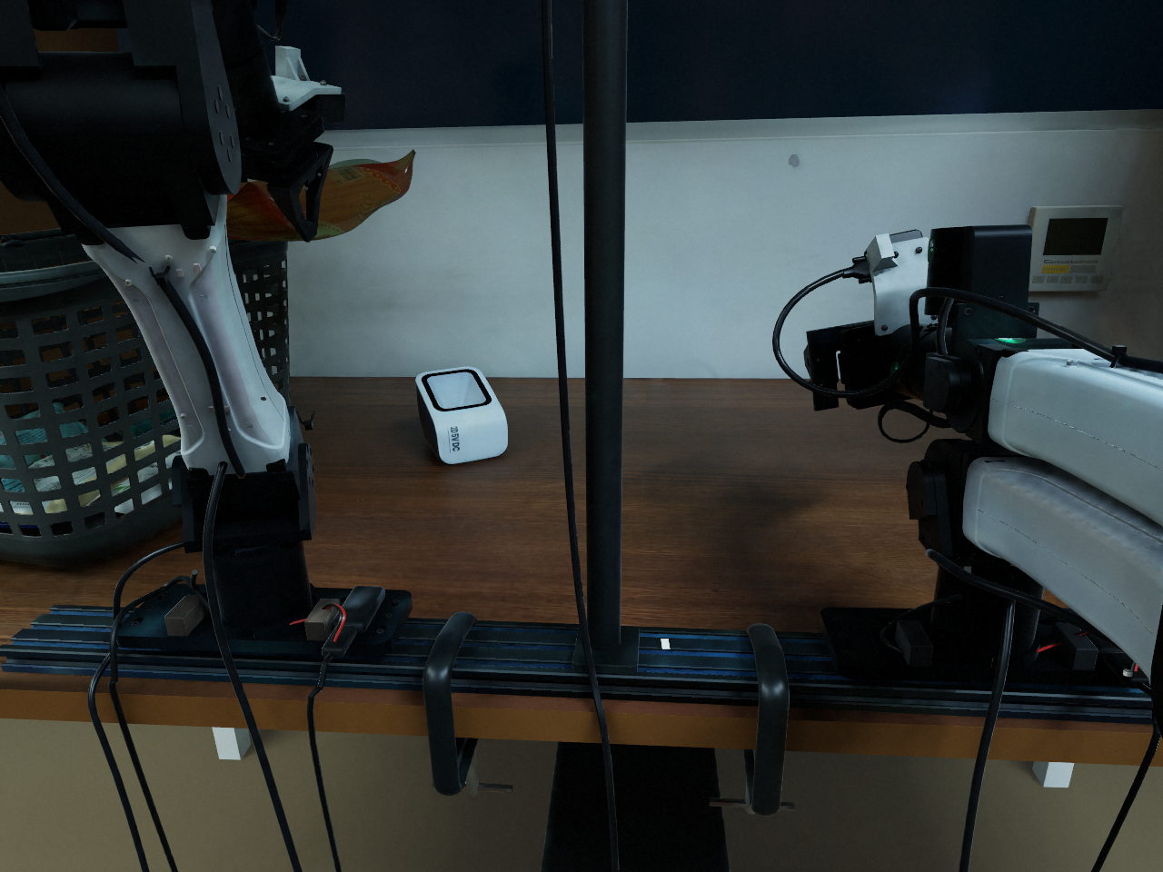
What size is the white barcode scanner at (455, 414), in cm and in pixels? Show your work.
Physical size ≈ 10.9 cm
Edges: (420, 421), (502, 407)
Size in pixels = √((502 - 420)² + (421 - 407)²) = 83 px
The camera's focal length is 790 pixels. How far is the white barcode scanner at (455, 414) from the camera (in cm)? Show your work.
Depth = focal length × physical size / size in pixels = 790 × 10.9 / 83 = 103.7 cm
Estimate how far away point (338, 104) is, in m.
0.680
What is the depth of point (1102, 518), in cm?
37.5
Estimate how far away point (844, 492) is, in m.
0.857
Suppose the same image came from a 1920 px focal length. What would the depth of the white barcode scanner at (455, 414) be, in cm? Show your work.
Depth = focal length × physical size / size in pixels = 1920 × 10.9 / 83 = 252.1 cm
